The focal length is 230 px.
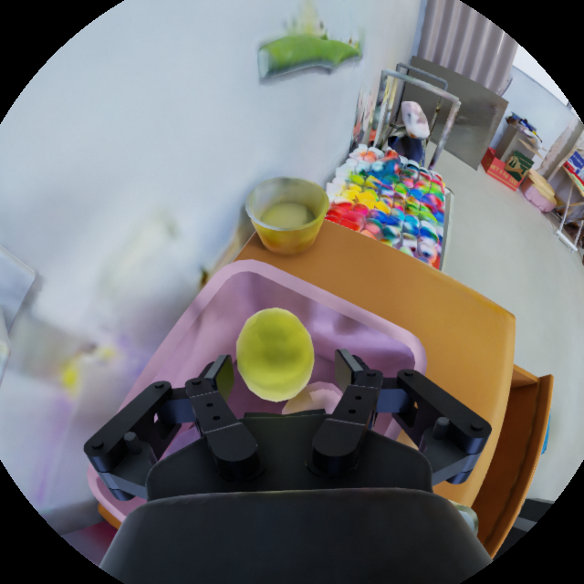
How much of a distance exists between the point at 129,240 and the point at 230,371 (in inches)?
4.68

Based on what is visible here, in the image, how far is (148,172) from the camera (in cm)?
12.5

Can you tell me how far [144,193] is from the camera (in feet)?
0.433

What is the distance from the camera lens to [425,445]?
0.058 m

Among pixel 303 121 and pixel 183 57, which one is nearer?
pixel 183 57

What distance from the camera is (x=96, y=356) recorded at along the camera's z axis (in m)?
0.138

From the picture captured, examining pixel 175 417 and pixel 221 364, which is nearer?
pixel 175 417

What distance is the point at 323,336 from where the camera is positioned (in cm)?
18.4

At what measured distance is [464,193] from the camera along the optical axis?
1084 millimetres

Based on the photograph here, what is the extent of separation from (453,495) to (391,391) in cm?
23.2

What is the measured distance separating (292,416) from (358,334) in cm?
9.4

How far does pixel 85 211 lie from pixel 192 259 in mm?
128

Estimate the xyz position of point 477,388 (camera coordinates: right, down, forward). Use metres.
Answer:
(0.220, 0.114, 0.196)

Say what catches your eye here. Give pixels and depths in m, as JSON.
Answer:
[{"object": "translucent yellow cup", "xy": [288, 224], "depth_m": 0.272}, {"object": "yellow-green ovoid", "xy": [280, 356], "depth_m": 0.105}]

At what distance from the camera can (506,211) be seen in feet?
3.460

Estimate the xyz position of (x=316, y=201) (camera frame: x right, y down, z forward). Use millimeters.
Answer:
(29, -109, 264)

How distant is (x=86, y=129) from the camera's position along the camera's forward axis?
0.220 feet

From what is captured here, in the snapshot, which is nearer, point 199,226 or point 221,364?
point 221,364
